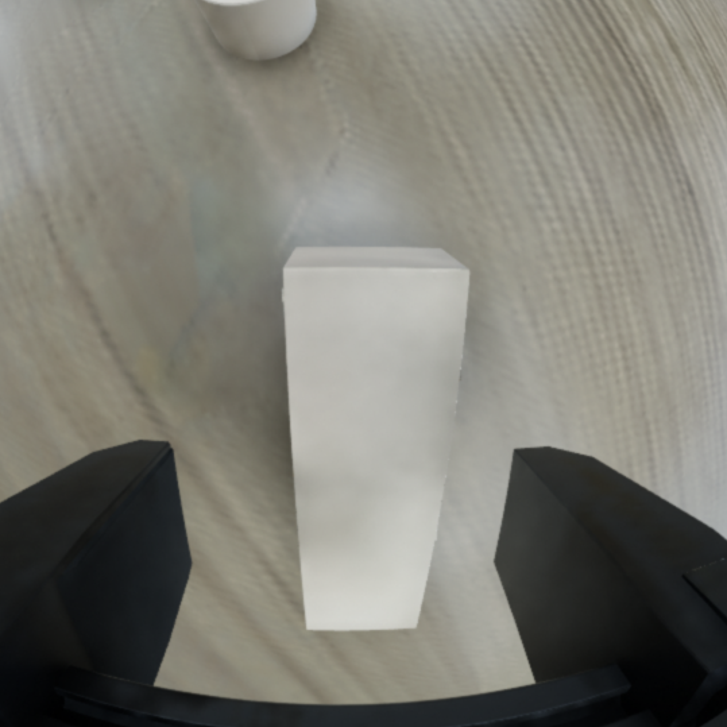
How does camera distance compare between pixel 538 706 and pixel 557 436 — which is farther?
pixel 557 436

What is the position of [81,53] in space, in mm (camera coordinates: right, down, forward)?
(-85, -94, 92)

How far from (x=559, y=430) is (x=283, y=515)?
0.09 metres

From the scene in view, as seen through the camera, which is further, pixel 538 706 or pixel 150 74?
pixel 150 74

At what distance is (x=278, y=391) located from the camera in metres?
0.12

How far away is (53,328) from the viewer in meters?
0.11

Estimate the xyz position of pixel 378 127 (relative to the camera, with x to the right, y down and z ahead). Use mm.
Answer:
(4, -61, 105)

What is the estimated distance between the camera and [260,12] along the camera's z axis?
74mm

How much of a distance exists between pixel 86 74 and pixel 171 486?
12.2 centimetres

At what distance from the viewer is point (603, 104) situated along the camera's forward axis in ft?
0.34

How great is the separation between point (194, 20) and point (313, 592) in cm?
15.5

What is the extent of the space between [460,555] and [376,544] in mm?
60

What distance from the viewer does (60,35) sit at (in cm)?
9.0

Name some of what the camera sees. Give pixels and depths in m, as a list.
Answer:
- long wooden block [372, 420]: 0.076 m
- short wooden cylinder [258, 23]: 0.078 m

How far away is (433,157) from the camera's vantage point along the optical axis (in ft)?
0.35

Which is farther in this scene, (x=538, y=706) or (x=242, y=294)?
(x=242, y=294)

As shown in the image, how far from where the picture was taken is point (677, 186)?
111mm

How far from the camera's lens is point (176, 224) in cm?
10.7
